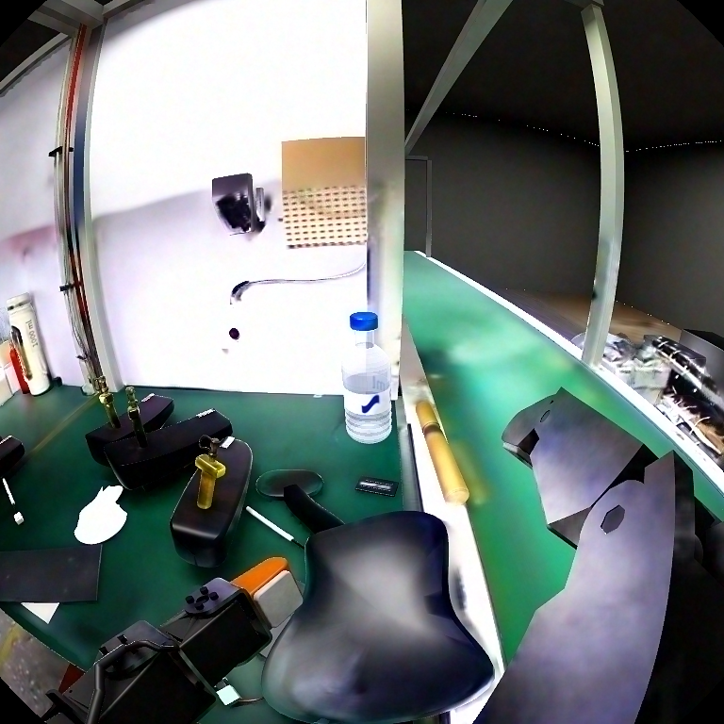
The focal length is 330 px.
1. Estimate, in the real 3D scene, the distance from the white tall bottle at 22,326 to the clear water bottle at 375,369.
Just about 33.9 inches.
2. How far into the scene is the point at 407,582, counting from the camera?
I'd estimate 9.0 inches.
3. What's the difference between how far the clear water bottle at 375,369 is and how far the point at 374,671 is from the camera?
10.1 inches more distance.
4. What is the depth value of the white tall bottle at 22,326?
Somewhere near 19.7 inches.
5. I'm wondering how far the point at 374,671 is from the white cloth at 106,518.
~13.8 inches
6. what is distance of the white cloth at 106,518 to the camera
Maybe 11.5 inches.
